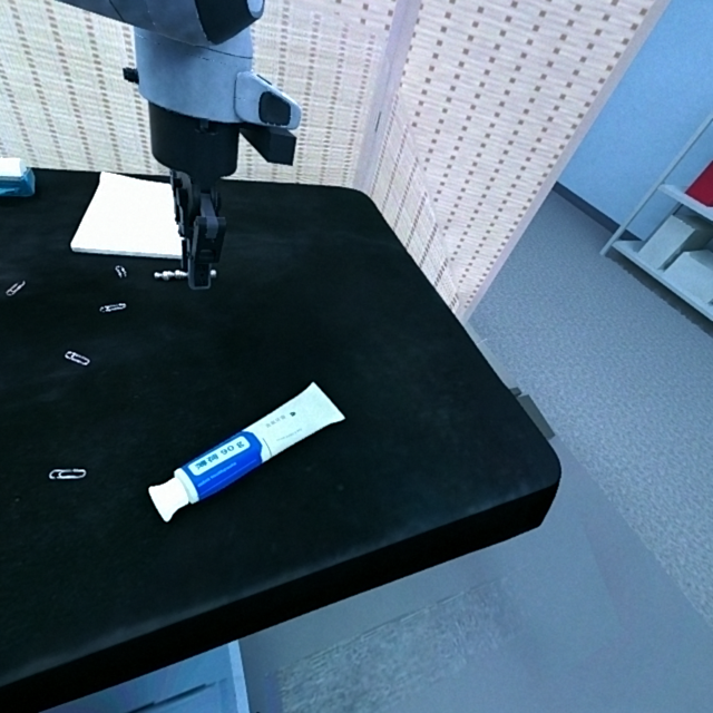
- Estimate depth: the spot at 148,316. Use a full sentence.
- The distance from the camera to the spot at 148,316 is 468 mm.
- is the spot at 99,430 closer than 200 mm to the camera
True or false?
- False
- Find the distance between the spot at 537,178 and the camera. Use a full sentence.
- The spot at 537,178 is at a depth of 1030 mm.
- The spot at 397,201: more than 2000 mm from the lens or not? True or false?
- False
